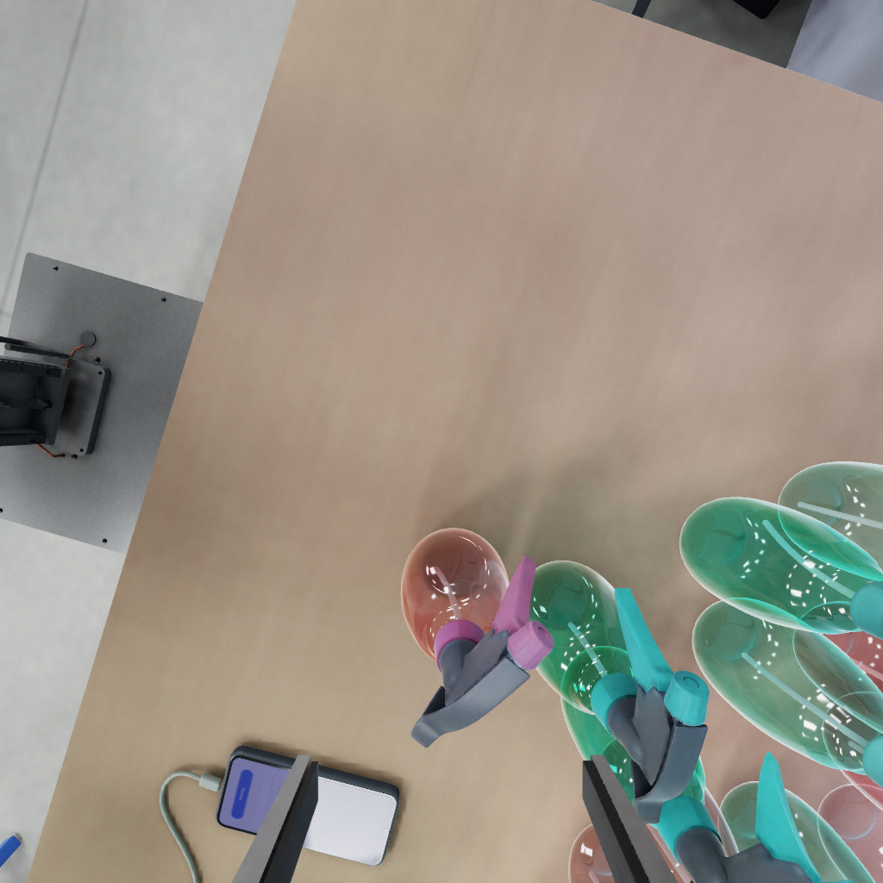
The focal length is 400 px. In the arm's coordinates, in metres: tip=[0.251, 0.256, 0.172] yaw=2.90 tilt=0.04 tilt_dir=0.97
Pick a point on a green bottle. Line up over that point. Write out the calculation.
Green bottle: at (739, 552)
Where the gripper would land: (449, 598)
Gap right in the picture ≈ 0.204 m
Gap up in the picture ≈ 0.018 m
Picture right, in the arm's axes = (cos(yaw), sin(yaw)) = (cos(2.90), sin(2.90)) = (-0.971, 0.239)
Picture up, in the arm's axes = (-sin(yaw), cos(yaw)) = (-0.239, -0.971)
Move = gap right · picture right + gap up · picture up = 0.204 · (-0.971, 0.239) + 0.018 · (-0.239, -0.971) = (-0.202, 0.031) m
New position = tip + move = (0.251, 0.256) + (-0.202, 0.031) = (0.049, 0.287) m
Distance to move = √((-0.202)² + 0.031²) = 0.204 m
Already lined up (within 0.02 m)? 0.204 ≥ 0.02, so no
